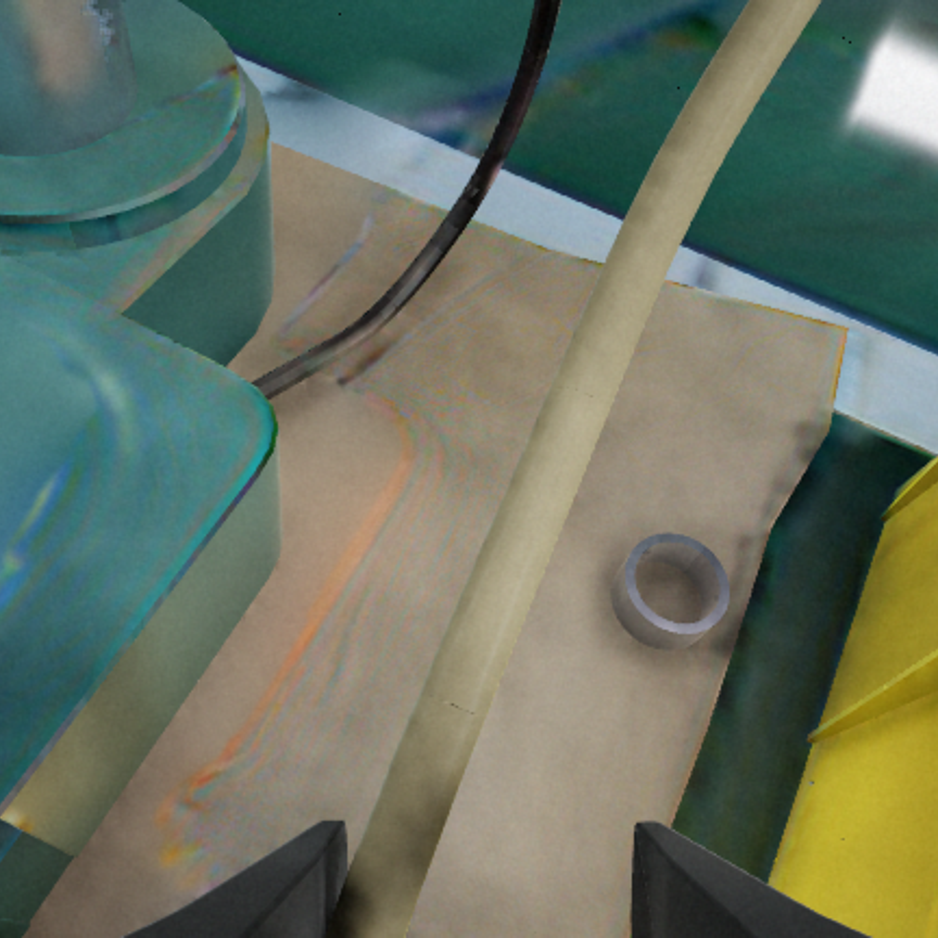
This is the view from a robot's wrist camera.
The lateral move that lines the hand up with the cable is 0.7 centimeters to the right.
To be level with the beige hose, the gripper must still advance 0.5 centimeters.
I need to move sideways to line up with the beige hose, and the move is 1.0 centimeters to the right.
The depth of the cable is 19.6 centimeters.
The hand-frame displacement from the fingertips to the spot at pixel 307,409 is 4.3 centimeters to the left, 3.8 centimeters up and 12.2 centimeters forward.
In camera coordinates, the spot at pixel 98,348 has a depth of 15.5 centimeters.
